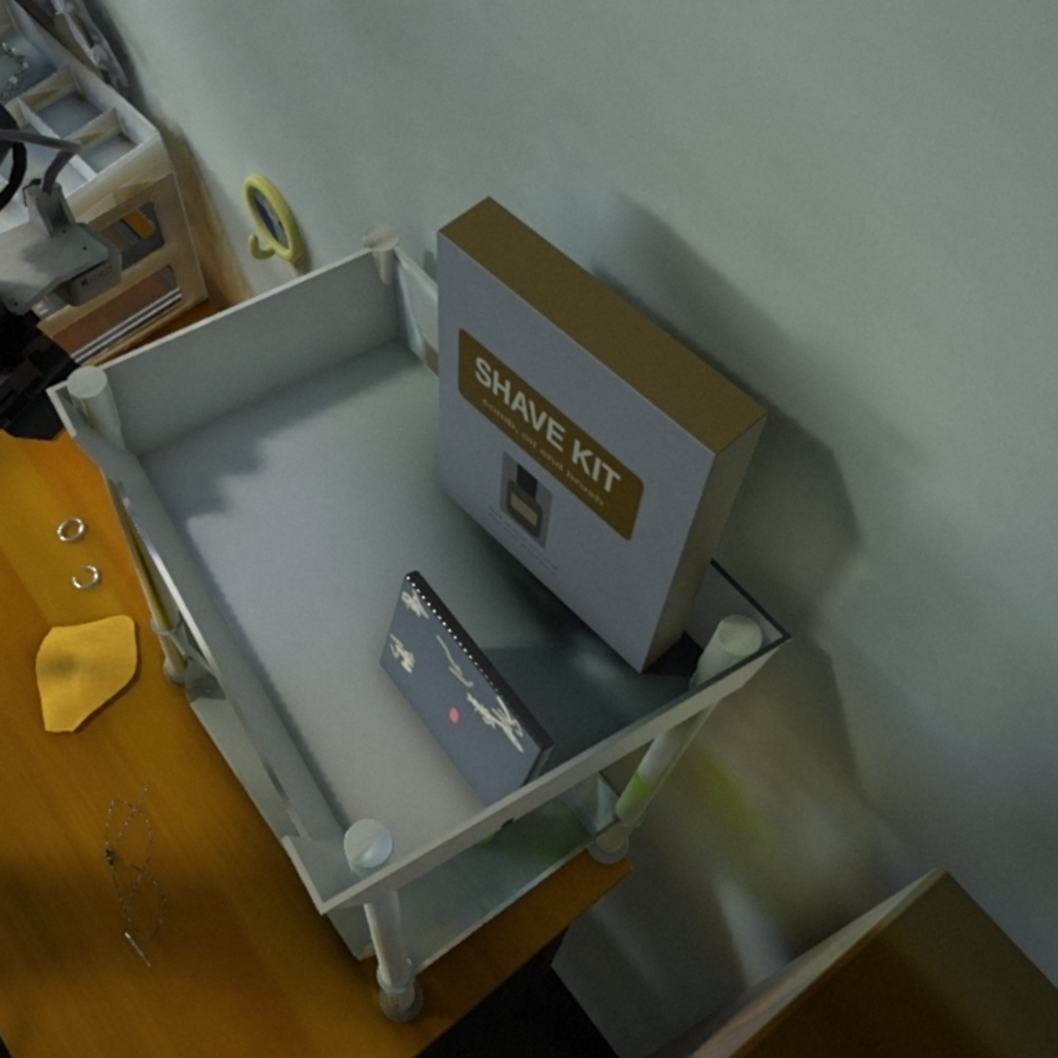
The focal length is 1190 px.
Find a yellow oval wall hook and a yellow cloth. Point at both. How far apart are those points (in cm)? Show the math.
Yellow oval wall hook: at (285, 245), depth ≈ 79.0 cm
Yellow cloth: at (84, 683), depth ≈ 82.5 cm
Offset across the image ≈ 32.9 cm
Depth offset = 82.5 - 79.0 = 3.5 cm
Total distance = sqrt(offset across the image^2 + depth offset^2) = sqrt(32.9^2 + 3.5^2) = 33.1 cm
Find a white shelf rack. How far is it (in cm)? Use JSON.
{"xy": [209, 437], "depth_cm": 61.3}
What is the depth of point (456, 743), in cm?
50.7
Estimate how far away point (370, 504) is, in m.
0.590
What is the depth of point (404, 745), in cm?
52.6
